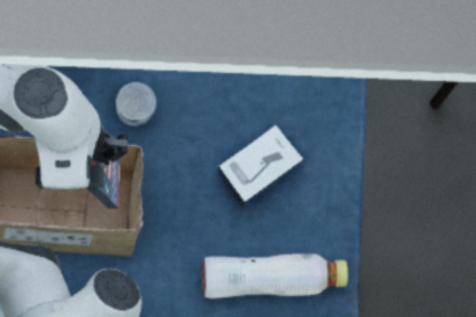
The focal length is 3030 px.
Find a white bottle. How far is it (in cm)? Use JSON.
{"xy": [309, 277], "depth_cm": 452.7}
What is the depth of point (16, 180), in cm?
460.7
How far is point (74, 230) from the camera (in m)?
4.442
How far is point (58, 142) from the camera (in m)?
4.076
